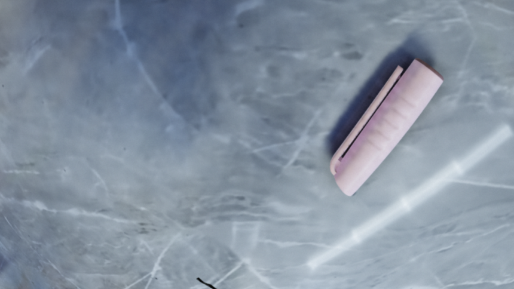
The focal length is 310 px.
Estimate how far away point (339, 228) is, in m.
0.145
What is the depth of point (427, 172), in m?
0.123
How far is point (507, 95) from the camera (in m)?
0.100
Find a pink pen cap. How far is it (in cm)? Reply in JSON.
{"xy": [386, 137], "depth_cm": 10.5}
